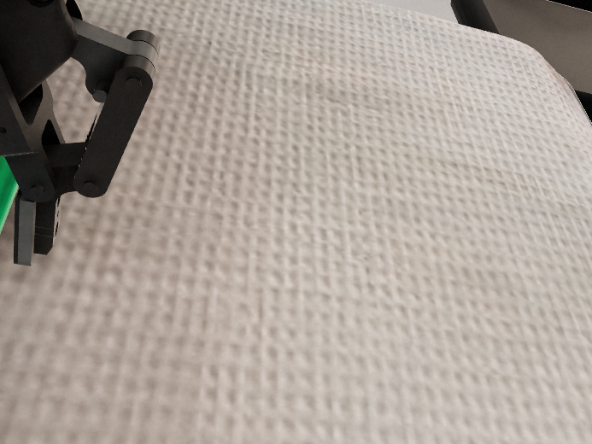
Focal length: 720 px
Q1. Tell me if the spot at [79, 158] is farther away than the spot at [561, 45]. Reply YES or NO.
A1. NO.

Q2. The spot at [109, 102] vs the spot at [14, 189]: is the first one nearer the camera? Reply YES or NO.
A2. YES.

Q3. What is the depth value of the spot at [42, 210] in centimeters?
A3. 27.5

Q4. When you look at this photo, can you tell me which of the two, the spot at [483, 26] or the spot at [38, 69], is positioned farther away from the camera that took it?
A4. spot at [483, 26]

